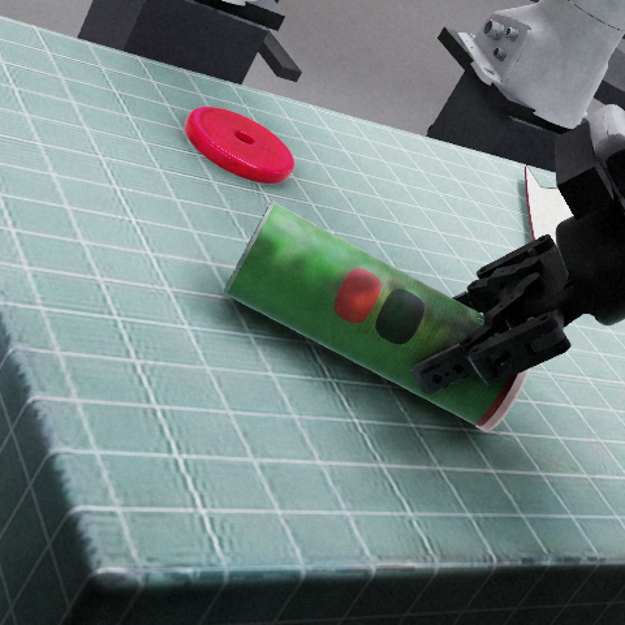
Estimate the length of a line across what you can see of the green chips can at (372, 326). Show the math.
Actual size ≈ 6.7 cm
Edge pixels: (354, 361), (402, 272)
Size in pixels = √((402 - 354)² + (361 - 272)²) = 101 px
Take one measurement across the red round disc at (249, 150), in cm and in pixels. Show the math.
Actual size ≈ 9.5 cm
Edge pixels: (187, 115), (290, 174)
Size in pixels = √((290 - 187)² + (174 - 115)²) = 119 px
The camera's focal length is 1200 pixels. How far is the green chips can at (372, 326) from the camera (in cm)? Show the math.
Depth = focal length × actual size / size in pixels = 1200 × 6.7 / 101 = 79.6 cm
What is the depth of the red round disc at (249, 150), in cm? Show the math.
Depth = focal length × actual size / size in pixels = 1200 × 9.5 / 119 = 95.8 cm
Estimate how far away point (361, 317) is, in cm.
76.9
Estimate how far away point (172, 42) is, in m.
1.270
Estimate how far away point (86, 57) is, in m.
0.997
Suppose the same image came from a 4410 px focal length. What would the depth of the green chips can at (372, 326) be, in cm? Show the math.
Depth = focal length × actual size / size in pixels = 4410 × 6.7 / 101 = 292.5 cm
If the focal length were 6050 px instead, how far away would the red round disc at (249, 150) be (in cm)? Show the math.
Depth = focal length × actual size / size in pixels = 6050 × 9.5 / 119 = 483.0 cm
